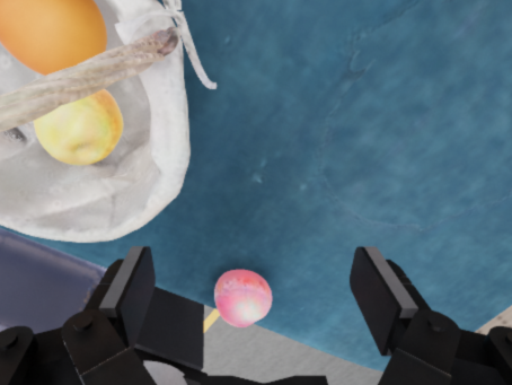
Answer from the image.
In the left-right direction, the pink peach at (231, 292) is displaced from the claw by 14 mm to the left.
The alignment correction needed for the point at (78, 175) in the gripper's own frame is 153 mm to the left and 23 mm down.
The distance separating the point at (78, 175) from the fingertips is 222 mm.
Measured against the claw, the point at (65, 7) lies left.
